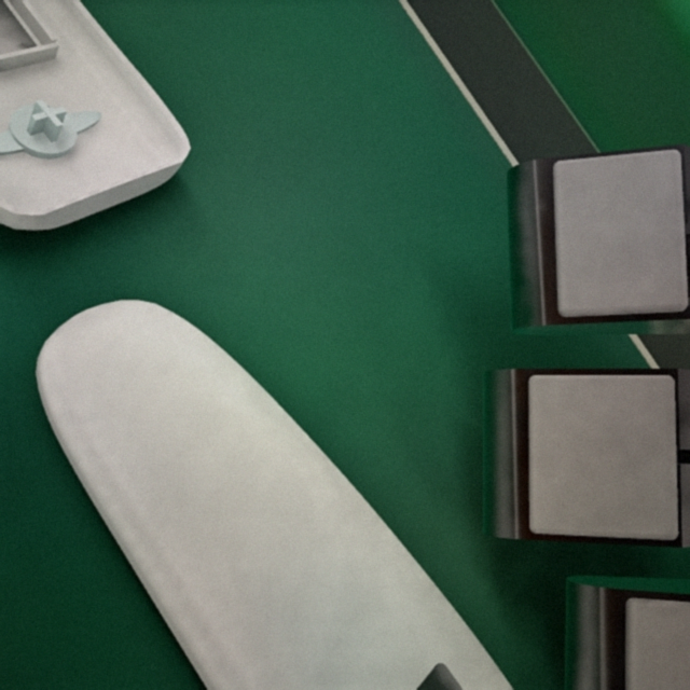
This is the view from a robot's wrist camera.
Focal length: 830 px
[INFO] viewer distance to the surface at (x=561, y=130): 225mm.
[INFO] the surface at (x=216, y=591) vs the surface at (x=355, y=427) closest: The surface at (x=216, y=591).
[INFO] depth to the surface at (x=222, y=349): 142mm.
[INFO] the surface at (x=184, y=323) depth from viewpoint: 141mm.
